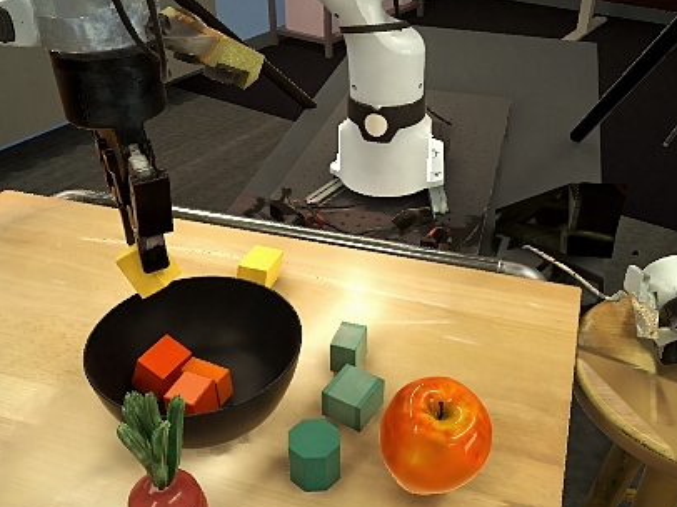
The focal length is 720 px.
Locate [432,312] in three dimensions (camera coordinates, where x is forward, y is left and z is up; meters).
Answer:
(0.701, -0.092, -0.058)

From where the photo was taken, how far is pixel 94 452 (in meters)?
0.56

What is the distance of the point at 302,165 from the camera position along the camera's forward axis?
4.066 feet

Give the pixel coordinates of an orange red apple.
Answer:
[447, 436]

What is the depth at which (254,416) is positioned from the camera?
0.53 metres

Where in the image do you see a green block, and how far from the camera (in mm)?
(324, 454), 507 mm

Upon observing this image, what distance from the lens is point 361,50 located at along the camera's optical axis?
100.8cm

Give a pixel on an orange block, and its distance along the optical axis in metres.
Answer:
(190, 366), 0.594 metres

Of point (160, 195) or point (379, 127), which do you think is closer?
point (160, 195)

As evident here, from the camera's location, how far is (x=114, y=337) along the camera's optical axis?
604mm

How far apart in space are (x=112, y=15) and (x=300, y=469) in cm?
33.3

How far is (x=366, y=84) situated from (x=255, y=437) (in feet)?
2.00

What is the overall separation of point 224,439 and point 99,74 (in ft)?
0.90

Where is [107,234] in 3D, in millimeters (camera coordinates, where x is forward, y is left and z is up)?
(829, 265, 22)

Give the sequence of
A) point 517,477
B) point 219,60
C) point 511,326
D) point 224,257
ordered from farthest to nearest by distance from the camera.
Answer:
point 224,257 → point 511,326 → point 517,477 → point 219,60

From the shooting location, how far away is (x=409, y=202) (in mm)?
1135

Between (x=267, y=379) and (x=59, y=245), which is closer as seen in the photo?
(x=267, y=379)

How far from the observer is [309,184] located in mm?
1185

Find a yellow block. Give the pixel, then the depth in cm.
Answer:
(165,277), 59.5 cm

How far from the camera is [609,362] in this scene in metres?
0.75

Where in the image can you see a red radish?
(165, 497)

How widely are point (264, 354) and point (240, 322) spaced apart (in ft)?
0.12
